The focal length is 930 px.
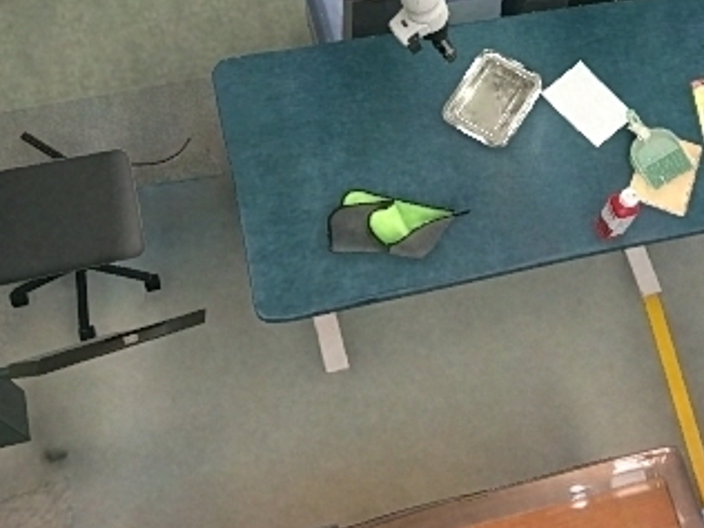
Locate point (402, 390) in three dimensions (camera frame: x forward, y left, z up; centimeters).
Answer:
(286.2, -15.5, -38.9)

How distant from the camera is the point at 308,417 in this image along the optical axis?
2.828m

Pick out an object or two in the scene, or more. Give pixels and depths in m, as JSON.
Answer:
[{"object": "white sheet", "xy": [595, 119], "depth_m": 2.364}, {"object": "silver tray", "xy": [500, 108], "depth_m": 2.368}, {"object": "green dustpan", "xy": [651, 157], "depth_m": 2.282}]

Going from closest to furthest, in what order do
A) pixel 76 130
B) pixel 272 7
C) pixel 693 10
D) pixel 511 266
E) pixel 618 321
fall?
1. pixel 511 266
2. pixel 693 10
3. pixel 618 321
4. pixel 76 130
5. pixel 272 7

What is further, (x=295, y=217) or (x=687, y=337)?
(x=687, y=337)

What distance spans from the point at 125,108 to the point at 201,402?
1.052m

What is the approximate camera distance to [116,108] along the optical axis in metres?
3.207

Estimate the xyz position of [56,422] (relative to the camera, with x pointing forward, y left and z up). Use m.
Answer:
(2.813, 0.852, -0.459)

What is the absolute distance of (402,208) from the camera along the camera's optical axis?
225.1 cm

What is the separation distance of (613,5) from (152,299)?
1.631m

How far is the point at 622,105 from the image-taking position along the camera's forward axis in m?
2.380

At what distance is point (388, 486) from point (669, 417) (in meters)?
0.901

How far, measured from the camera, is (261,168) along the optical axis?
2291 millimetres

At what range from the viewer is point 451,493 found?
2.750 m

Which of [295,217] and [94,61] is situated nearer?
[295,217]

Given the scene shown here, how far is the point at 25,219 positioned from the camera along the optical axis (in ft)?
8.359

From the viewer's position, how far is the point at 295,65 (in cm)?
240.3

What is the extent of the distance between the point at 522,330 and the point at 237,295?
0.907 metres
